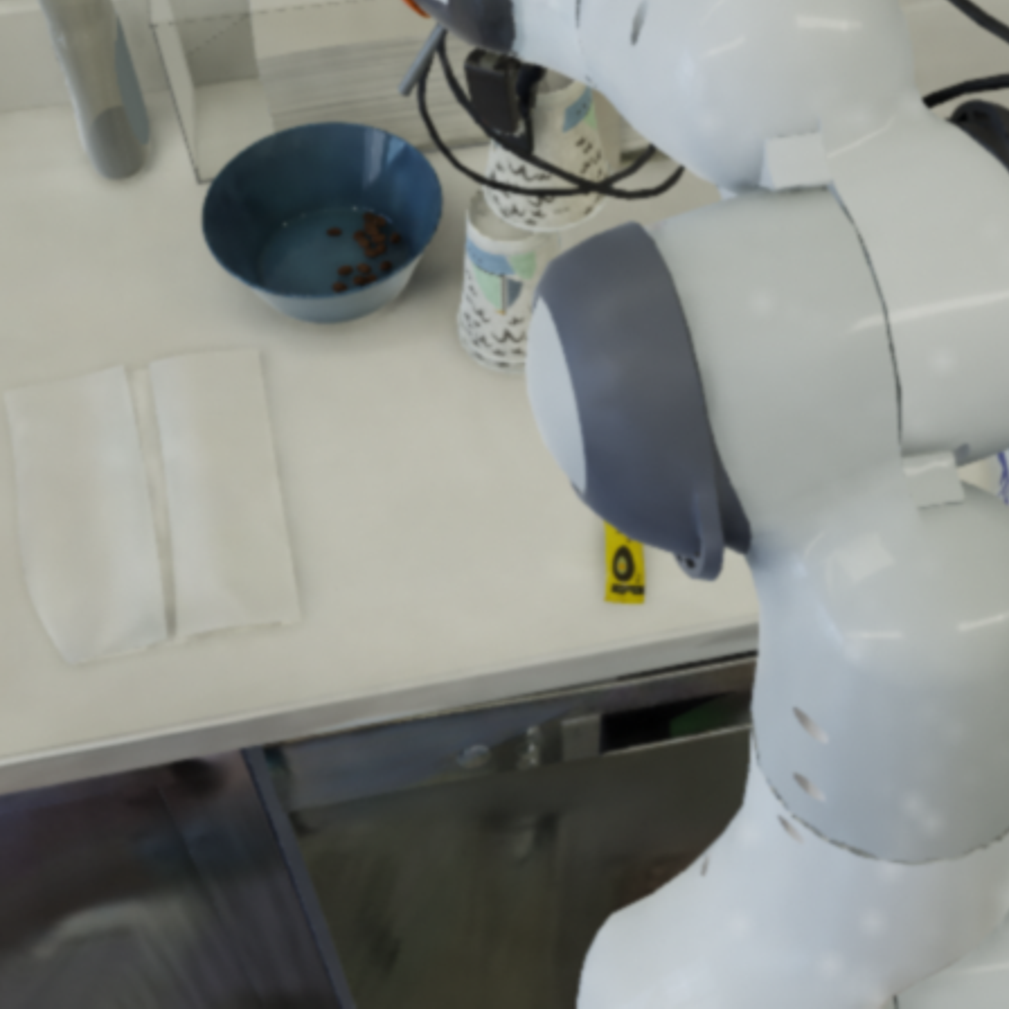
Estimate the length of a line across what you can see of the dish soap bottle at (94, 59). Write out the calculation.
True span ≈ 5.4 cm
Opposite edges: (61, 70), (127, 49)
Apparent span = √((127 − 61)² + (70 − 49)²) = 69 px
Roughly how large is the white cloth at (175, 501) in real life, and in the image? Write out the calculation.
True span ≈ 17.6 cm
Opposite edges: (18, 527), (279, 484)
Apparent span = √((279 − 18)² + (527 − 484)²) = 265 px
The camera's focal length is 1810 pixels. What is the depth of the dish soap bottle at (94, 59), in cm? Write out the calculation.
Distance = focal length × true span / apparent span = 1810 × 5.4 / 69 = 141.7 cm
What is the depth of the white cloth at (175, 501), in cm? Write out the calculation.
Distance = focal length × true span / apparent span = 1810 × 17.6 / 265 = 120.2 cm
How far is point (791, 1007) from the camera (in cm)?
70.2
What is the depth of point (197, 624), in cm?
117.7
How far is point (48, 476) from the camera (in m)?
1.253
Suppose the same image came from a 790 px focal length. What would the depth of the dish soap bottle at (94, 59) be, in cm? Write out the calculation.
Distance = focal length × true span / apparent span = 790 × 5.4 / 69 = 61.8 cm
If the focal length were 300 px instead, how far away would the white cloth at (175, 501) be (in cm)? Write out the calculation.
Distance = focal length × true span / apparent span = 300 × 17.6 / 265 = 19.9 cm
